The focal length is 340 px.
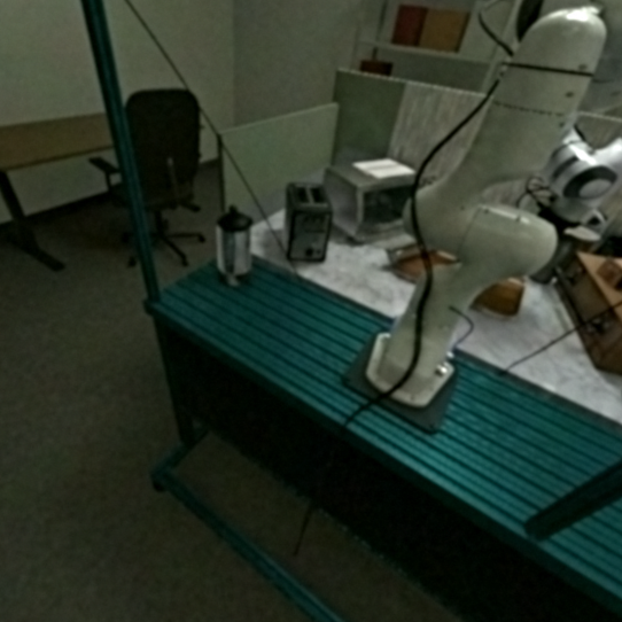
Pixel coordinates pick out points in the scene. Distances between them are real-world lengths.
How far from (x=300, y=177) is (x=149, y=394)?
1244 millimetres

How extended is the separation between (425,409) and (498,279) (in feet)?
1.00

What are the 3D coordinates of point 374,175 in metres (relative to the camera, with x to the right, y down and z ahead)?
(0.220, -0.487, 1.241)

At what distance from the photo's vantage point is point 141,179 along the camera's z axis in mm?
1963

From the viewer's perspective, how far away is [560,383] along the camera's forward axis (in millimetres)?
876

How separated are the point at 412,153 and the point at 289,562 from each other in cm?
164.5

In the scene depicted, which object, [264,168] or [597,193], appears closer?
[597,193]

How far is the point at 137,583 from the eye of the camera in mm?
1101

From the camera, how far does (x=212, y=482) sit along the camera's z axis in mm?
1377

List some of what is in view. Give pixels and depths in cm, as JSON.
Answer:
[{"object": "tea caddy", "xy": [609, 270], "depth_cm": 101.0}, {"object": "black toaster", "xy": [310, 218], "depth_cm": 102.9}]

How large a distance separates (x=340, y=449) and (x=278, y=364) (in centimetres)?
23.2

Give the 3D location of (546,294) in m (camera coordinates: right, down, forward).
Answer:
(0.764, -0.055, 1.180)

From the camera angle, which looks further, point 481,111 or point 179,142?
point 179,142

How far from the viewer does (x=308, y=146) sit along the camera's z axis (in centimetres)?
139.7

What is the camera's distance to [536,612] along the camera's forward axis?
0.69 m

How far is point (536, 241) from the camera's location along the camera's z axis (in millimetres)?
565

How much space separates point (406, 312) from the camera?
0.77 metres

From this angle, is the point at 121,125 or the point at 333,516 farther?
the point at 333,516
